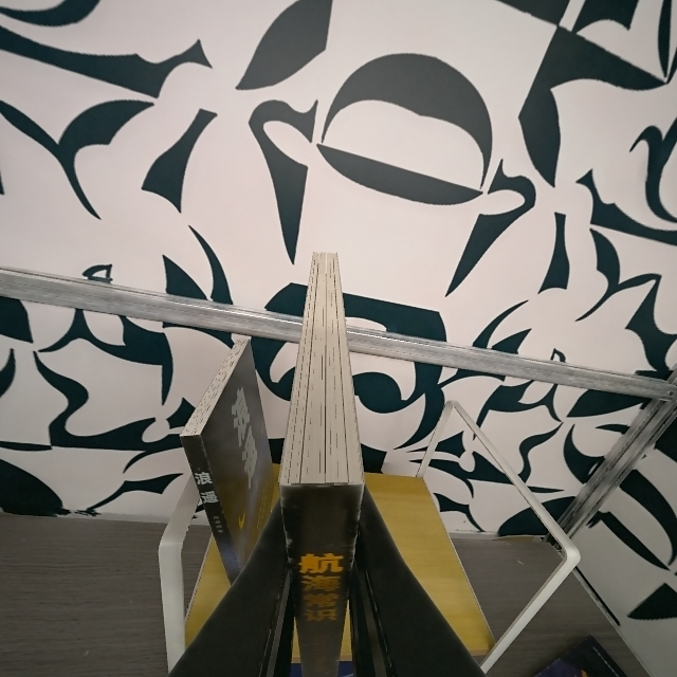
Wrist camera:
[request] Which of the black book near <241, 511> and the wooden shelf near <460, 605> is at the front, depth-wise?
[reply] black book
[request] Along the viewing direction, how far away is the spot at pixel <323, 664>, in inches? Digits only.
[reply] 3.8
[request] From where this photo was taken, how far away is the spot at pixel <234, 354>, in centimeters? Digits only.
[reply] 26.4
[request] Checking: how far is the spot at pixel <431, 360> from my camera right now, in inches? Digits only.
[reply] 16.7
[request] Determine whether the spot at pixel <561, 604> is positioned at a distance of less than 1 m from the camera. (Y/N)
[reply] Y
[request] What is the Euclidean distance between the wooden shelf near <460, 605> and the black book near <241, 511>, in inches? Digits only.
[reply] 10.2
